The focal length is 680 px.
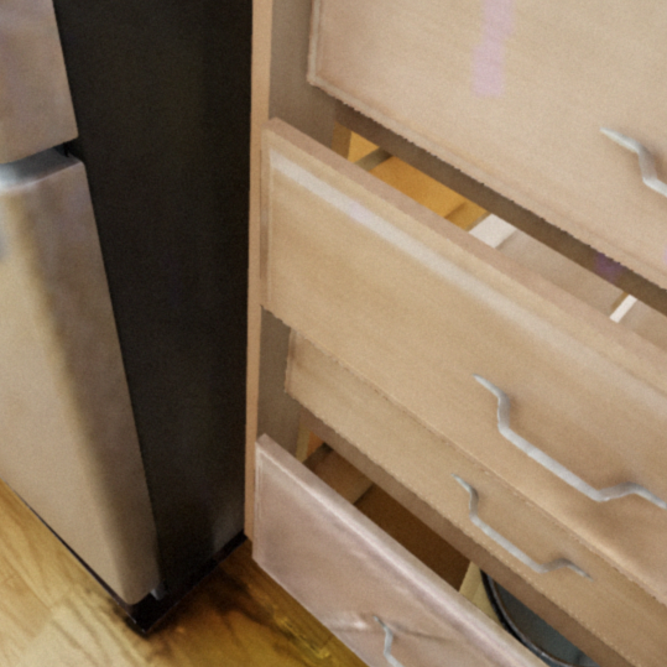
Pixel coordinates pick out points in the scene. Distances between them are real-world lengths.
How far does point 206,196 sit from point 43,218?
12.8 centimetres

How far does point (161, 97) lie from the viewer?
42.0 cm

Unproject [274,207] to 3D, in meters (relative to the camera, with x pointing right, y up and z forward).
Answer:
(-0.036, 0.077, 0.420)

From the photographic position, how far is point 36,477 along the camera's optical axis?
29.53 inches

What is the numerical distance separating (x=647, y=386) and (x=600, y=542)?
0.403 ft

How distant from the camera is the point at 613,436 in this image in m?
0.33

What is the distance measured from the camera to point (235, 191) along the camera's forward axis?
0.52 metres

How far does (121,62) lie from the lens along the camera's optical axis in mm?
386

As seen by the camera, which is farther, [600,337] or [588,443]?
[588,443]

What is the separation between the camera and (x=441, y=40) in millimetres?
325

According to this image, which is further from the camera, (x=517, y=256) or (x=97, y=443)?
(x=97, y=443)

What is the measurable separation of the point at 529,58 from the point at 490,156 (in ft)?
0.17

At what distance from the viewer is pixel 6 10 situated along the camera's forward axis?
0.32 metres

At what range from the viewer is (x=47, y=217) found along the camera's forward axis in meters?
0.41

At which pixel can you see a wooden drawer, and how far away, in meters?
(542, 395), 0.348 meters

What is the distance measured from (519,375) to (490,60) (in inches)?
6.17

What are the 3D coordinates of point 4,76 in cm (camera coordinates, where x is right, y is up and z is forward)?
(-15.9, 12.5, 34.0)

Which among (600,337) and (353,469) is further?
(353,469)
